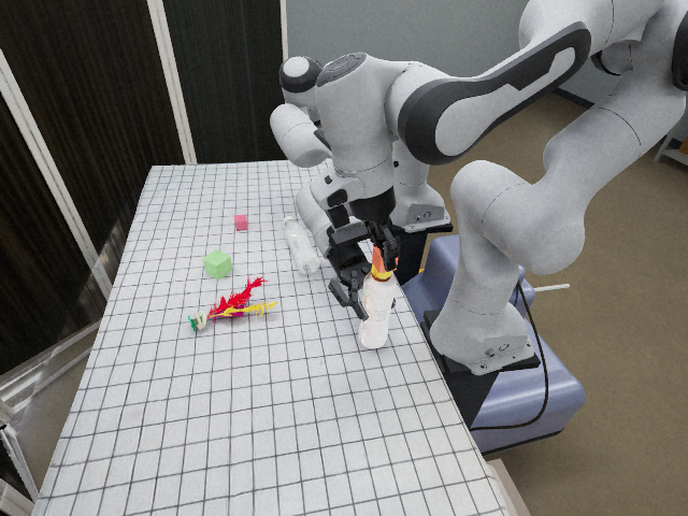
The depth at pixel (281, 181) is 139.2cm.
Compared with the white drink bottle near (376, 332), pixel (147, 70) is farther from the lens by 69.9cm.
The distance separating the feathered toy near (240, 299) and the green cube near (219, 264) is roughly 12.8cm.
With pixel (491, 245) set to zero depth, the green cube near (219, 264) sits at 26.4cm.
Seen from the camera, the clear plastic bottle near (300, 244) lies at a depth of 101.4cm.
Compared with pixel (117, 504), pixel (70, 101) is farther from the lens by 68.6cm.
